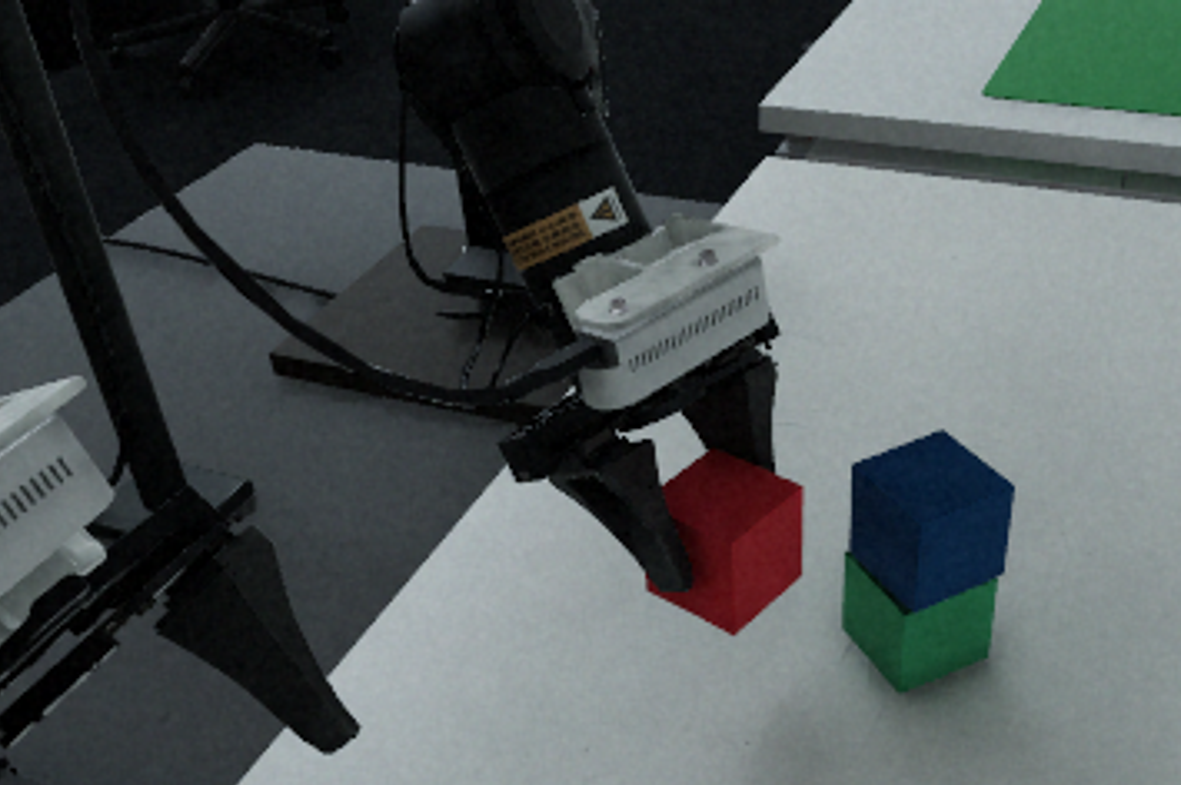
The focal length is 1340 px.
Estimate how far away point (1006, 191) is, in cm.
101.6
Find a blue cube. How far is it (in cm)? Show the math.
Pixel: (959, 537)
Endpoints: (849, 551), (1014, 486)
Apparent size = √((1014 − 849)² + (551 − 486)²) = 177 px
Actual size ≈ 8.2 cm
Distance from the camera = focal length × actual size ÷ apparent size = 1340 × 8.2 ÷ 177 = 62.1 cm
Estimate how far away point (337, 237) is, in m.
1.111
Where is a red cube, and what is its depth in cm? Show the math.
Pixel: (763, 510)
Endpoints: (694, 615), (761, 466)
Apparent size = √((761 − 694)² + (615 − 466)²) = 163 px
Actual size ≈ 7.0 cm
Distance from the camera = focal length × actual size ÷ apparent size = 1340 × 7.0 ÷ 163 = 57.5 cm
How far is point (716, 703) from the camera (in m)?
0.615
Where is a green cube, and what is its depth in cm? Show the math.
Pixel: (866, 623)
Endpoints: (841, 617), (990, 644)
Apparent size = √((990 − 841)² + (644 − 617)²) = 151 px
Actual size ≈ 7.0 cm
Distance from the camera = focal length × actual size ÷ apparent size = 1340 × 7.0 ÷ 151 = 62.1 cm
